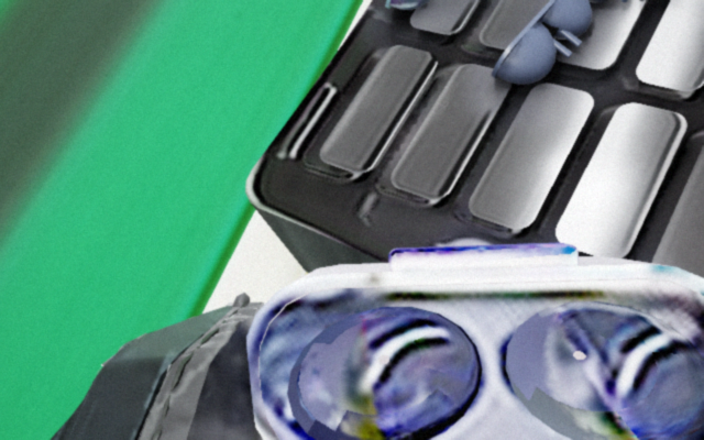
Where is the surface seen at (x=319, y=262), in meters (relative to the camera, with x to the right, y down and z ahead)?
(-0.013, 0.017, 0.311)

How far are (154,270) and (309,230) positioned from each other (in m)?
0.122

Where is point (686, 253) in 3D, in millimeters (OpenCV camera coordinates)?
(102, 10, 239)

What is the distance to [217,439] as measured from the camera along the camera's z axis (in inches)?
2.82

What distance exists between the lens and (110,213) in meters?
0.401

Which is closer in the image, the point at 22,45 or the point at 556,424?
the point at 556,424

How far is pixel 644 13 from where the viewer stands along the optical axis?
30.0cm

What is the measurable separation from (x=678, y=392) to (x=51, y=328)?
337 mm

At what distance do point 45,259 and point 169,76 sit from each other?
0.407ft

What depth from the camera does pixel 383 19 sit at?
33.3cm

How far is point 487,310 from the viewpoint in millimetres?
85

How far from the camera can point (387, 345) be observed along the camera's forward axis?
3.88 inches

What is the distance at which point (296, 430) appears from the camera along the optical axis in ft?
0.288

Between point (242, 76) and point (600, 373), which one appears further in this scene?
point (242, 76)

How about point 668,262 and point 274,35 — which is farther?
point 274,35

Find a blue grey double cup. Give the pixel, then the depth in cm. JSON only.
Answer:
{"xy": [510, 67], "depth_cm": 28.1}

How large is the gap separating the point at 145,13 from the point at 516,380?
443mm

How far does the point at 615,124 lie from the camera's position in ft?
0.885
